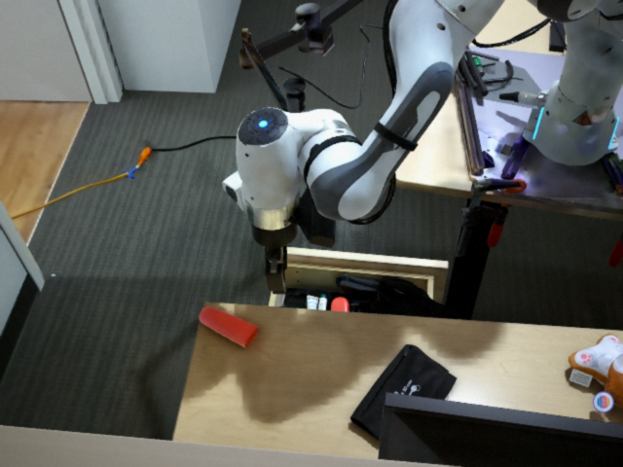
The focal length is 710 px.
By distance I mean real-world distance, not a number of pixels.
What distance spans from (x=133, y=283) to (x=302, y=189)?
0.665 m

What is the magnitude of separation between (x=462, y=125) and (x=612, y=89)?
335mm

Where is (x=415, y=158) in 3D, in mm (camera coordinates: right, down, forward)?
(220, -160, 1504)

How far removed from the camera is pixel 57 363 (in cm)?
209.0

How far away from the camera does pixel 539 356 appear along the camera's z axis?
1.203 metres

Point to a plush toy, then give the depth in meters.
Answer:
(592, 361), 1.138 meters

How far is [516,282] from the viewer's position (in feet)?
7.278

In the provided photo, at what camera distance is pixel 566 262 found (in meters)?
2.262

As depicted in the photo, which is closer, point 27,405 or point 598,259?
point 27,405

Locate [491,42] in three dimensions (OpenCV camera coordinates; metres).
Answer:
(0.442, -0.471, 1.741)

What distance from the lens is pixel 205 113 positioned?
276.9 cm

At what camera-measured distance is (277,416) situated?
1.149 m

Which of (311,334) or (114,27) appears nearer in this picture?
(311,334)

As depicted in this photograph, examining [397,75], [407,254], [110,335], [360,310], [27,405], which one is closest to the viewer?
[397,75]

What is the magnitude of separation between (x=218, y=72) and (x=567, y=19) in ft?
6.916

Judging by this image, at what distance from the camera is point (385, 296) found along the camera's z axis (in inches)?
56.91

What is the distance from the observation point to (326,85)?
2.853 meters

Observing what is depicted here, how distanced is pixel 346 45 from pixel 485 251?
1.616m
